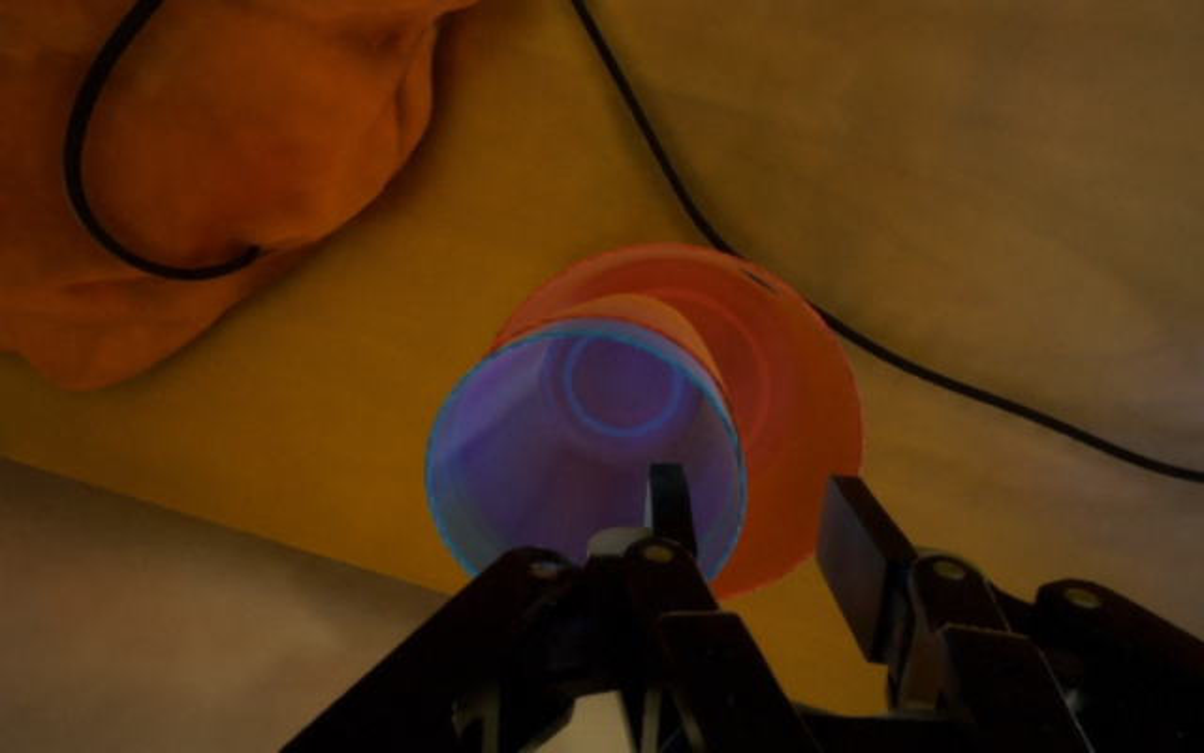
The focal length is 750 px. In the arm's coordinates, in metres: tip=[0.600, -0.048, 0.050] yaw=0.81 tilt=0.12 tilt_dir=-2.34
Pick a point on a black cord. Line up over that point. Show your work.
Black cord: at (860, 343)
Going straight down, the gripper lands at: (742, 469)
Gap right in the image ≈ 0.037 m
Gap up in the image ≈ 0.021 m
Image right, in the arm's axes = (cos(yaw), sin(yaw)) = (cos(0.81), sin(0.81)) = (0.689, 0.724)
Image up, in the arm's axes = (-sin(yaw), cos(yaw)) = (-0.724, 0.689)
Move = gap right × image right + gap up × image up = 0.037 × (0.689, 0.724) + 0.021 × (-0.724, 0.689) = (0.010, 0.041) m
Target = tip + move = (0.600, -0.048) + (0.010, 0.041) = (0.610, -0.007) m
Distance to move = √(0.010² + 0.041²) = 0.042 m
Lined up before the move (within 0.02 m)? 0.042 ≥ 0.02, so no
